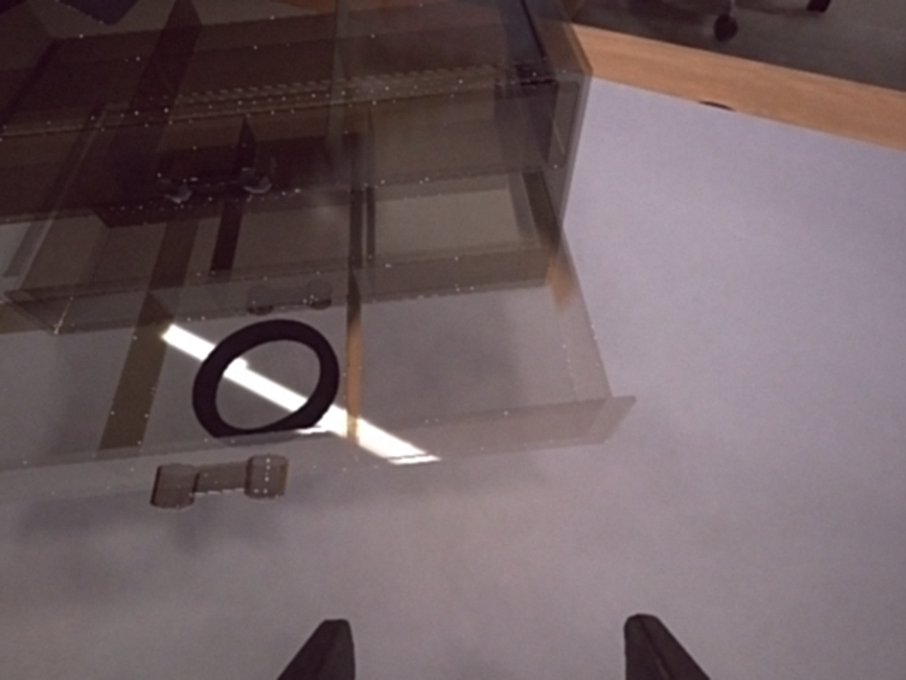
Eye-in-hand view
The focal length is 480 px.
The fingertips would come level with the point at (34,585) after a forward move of 59 mm.
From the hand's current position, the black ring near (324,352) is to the left.
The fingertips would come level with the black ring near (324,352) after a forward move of 84 mm.
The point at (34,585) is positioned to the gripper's left.
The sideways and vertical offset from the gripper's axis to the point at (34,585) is 157 mm to the left and 61 mm down.
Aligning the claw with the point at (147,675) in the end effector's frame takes 106 mm to the left and 74 mm down.
